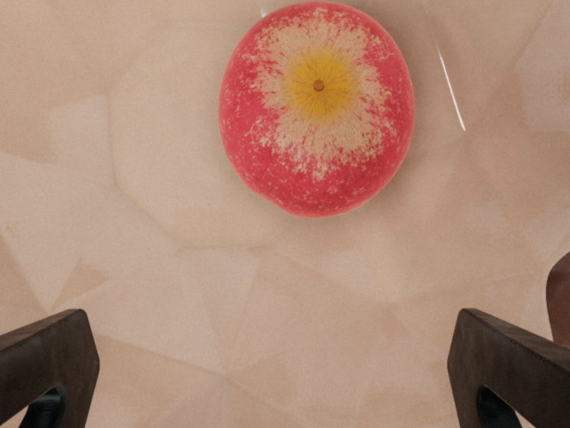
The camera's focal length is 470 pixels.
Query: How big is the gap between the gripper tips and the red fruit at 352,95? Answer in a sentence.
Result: The distance separating the red fruit at 352,95 from the fingertips is 66 mm.
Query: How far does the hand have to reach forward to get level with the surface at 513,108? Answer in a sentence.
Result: For the fingertips to be even with the surface at 513,108, the arm must advance 82 mm.
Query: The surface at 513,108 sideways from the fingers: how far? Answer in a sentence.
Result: Centering the tool tip on the surface at 513,108 calls for a sideways translation of 73 mm right.
